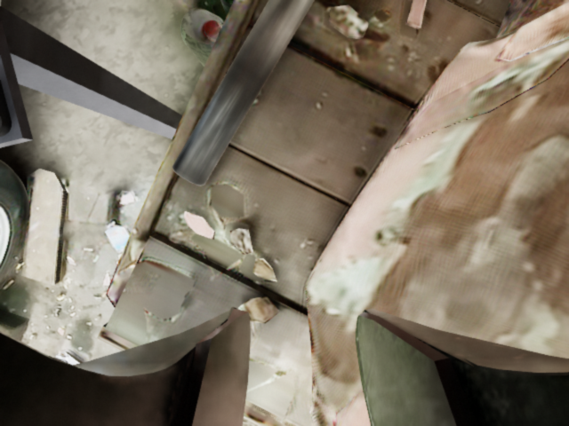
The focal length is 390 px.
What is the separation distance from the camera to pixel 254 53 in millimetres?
275

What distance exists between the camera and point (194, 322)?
1.063 feet

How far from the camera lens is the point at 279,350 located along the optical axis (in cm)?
32.3

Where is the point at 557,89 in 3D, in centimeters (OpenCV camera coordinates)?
(10.0, -4.5, 14.4)

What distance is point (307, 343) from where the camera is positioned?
1.058ft

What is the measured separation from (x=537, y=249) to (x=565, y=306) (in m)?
0.019

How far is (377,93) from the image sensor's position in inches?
12.07

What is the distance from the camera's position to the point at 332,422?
6.93 inches

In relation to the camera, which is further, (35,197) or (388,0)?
(35,197)

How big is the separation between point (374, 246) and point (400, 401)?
0.486 ft

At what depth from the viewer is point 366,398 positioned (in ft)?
0.327

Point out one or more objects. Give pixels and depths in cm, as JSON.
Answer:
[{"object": "chunky chip", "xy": [258, 306], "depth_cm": 31.1}, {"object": "mottled fragment", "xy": [353, 21], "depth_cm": 29.4}, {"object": "long pink chip", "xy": [412, 18], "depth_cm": 29.6}, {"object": "oval pink chip", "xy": [200, 226], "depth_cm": 31.3}]

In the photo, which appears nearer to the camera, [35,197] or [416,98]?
[416,98]

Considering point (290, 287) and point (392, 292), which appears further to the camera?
point (290, 287)

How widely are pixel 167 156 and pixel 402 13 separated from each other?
220 millimetres

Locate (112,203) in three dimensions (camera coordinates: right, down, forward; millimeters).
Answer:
(-476, -26, 1087)

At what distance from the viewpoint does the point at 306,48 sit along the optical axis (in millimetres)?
306

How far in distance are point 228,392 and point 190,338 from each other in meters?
0.017
